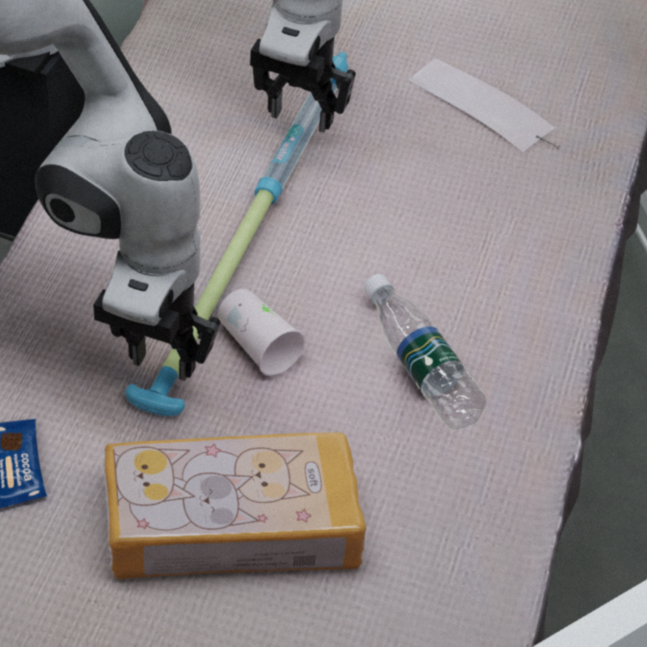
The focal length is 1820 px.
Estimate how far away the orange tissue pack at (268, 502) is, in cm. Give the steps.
True size: about 27.1 cm
Edges: (107, 510), (358, 499)
Size in the image = sqrt((358 - 107)^2 + (510 - 499)^2) = 251 px
Depth = focal length * true size / size in the image = 1820 * 27.1 / 251 = 196.5 cm
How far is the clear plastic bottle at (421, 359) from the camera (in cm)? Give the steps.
True size: about 5.8 cm
Edges: (406, 370), (446, 342)
Size in the image = sqrt((446 - 406)^2 + (370 - 342)^2) = 49 px
Depth = focal length * true size / size in the image = 1820 * 5.8 / 49 = 215.4 cm
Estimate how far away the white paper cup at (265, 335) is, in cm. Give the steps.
True size: about 11.5 cm
Edges: (226, 296), (293, 364)
Size in the image = sqrt((293 - 226)^2 + (364 - 296)^2) = 95 px
Depth = focal length * true size / size in the image = 1820 * 11.5 / 95 = 220.3 cm
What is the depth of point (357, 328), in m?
2.238
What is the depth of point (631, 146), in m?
2.494
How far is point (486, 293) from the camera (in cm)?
228.8
